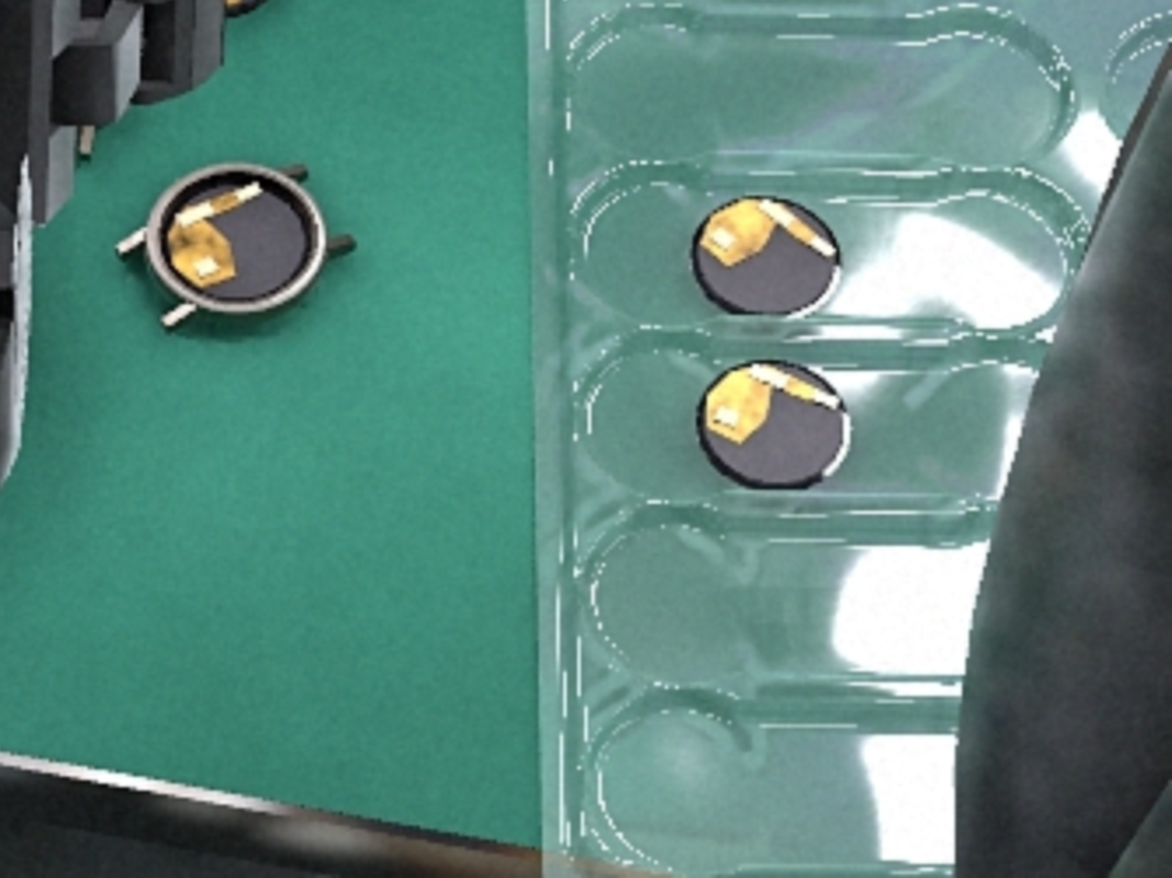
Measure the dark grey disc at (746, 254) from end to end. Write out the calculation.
Actual size ≈ 3.6 cm
Edge pixels: (689, 251), (839, 260)
Size in pixels = sqrt((839 - 689)^2 + (260 - 251)^2) = 150 px
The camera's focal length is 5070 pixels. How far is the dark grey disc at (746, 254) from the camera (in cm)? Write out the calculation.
Depth = focal length * actual size / size in pixels = 5070 * 3.6 / 150 = 121.7 cm
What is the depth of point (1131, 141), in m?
0.647
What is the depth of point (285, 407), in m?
1.211
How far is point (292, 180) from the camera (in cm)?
124.1
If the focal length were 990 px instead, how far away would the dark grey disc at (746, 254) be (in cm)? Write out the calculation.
Depth = focal length * actual size / size in pixels = 990 * 3.6 / 150 = 23.8 cm
